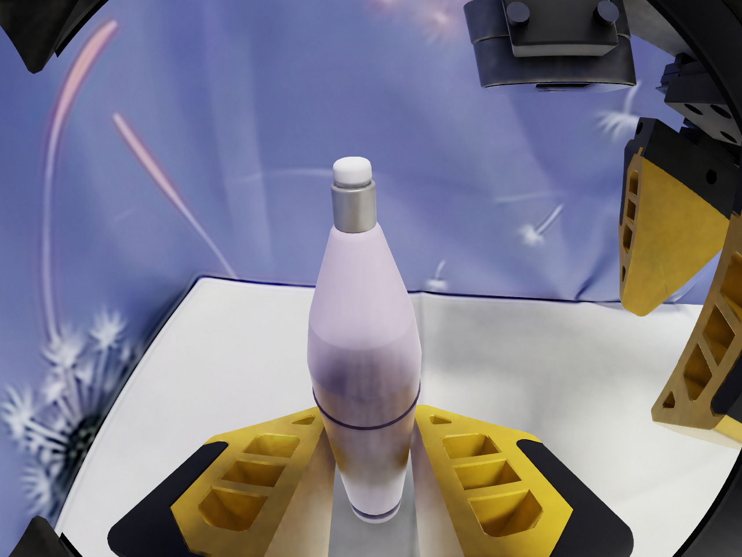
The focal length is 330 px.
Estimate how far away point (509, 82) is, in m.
0.061
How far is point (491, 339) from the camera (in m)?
0.202
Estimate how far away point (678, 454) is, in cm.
11.1
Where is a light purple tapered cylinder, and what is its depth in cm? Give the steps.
Pixel: (360, 430)
Endpoints: (307, 345), (416, 326)
Size in pixels = √((416 − 307)² + (345 − 326)²) = 111 px
Actual size ≈ 1.8 cm
Distance from the camera = focal length × actual size / size in pixels = 330 × 1.8 / 111 = 5.4 cm
